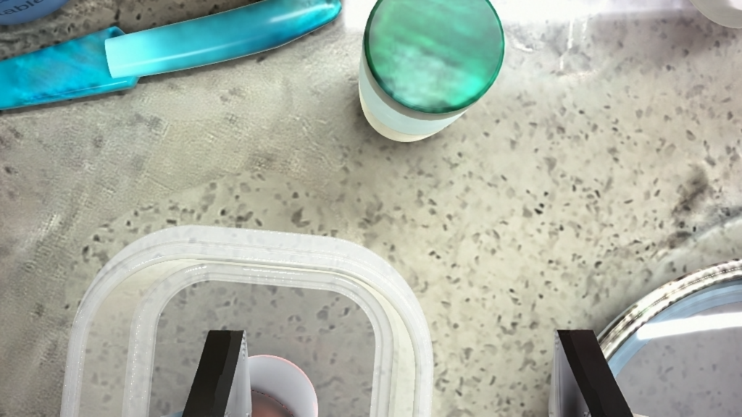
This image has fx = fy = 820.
Operator: Sideways and up-down adjustment to point the claw at the blue rod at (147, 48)?
[1] right 3.8 inches, then up 1.1 inches [2] left 3.8 inches, then down 1.1 inches [3] left 3.8 inches, then up 1.1 inches [4] right 3.8 inches, then down 1.1 inches
Robot: 3
Operator: I want to know the distance between the gripper fingertips and the point at (10, 46).
[1] 14.7 inches [2] 10.0 inches
Robot: 2
Operator: How far forward along the approach axis does the blue rod sit relative to the gripper's fingertips?
[1] 7.3 inches [2] 11.6 inches [3] 4.6 inches
Robot: 1
Operator: Which way is the point at (469, 85), left or right of the gripper jaws?
[1] left [2] right
Robot: 2
